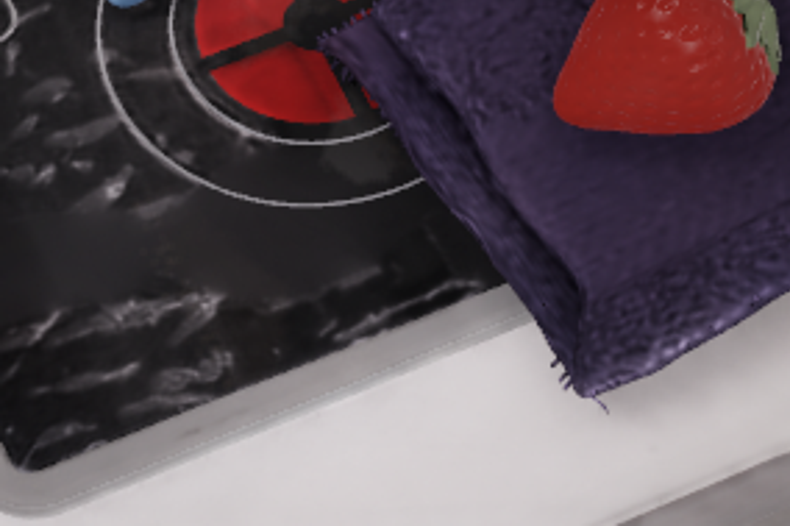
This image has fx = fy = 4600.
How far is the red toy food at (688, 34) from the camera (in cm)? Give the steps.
Actual size ≈ 4.0 cm
Endpoints: (578, 34), (778, 34)
Apparent size = 778 − 578 = 200 px
Distance = focal length × actual size ÷ apparent size = 4600 × 4.0 ÷ 200 = 92.0 cm
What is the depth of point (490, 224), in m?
0.935
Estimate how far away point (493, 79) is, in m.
0.945
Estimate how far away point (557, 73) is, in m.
0.946
